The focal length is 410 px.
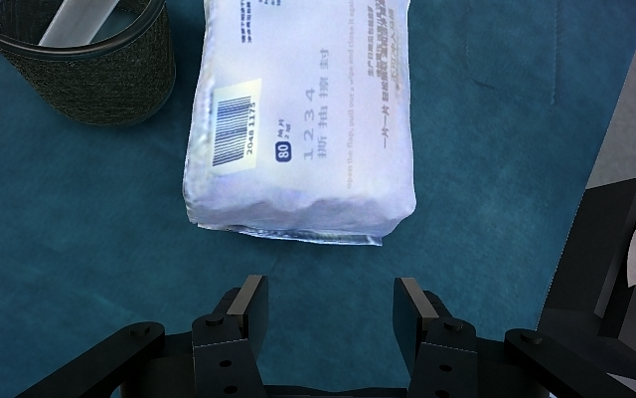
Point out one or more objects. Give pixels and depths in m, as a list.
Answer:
- light blue wipes pack (308, 125): 0.183 m

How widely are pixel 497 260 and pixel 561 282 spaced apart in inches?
4.52

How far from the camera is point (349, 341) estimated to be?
0.27 meters

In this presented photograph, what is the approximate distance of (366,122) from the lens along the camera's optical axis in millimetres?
186

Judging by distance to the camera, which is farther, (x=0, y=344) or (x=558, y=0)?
(x=558, y=0)

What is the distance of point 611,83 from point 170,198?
0.40m

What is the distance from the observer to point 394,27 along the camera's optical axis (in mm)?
199

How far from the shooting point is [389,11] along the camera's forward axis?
20.0 centimetres

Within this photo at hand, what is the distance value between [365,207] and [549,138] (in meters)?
0.24

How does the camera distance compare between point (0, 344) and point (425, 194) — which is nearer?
point (0, 344)

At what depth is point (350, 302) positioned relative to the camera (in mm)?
278

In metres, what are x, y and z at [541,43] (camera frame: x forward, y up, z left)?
(0.367, 0.141, -0.202)

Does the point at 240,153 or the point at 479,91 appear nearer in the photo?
the point at 240,153

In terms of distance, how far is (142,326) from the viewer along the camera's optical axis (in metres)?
0.11

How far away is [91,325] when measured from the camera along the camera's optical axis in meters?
0.23

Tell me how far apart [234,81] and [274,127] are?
28mm

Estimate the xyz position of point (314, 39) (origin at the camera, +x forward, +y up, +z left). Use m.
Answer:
(0.189, 0.074, 0.002)

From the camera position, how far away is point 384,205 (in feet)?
0.62
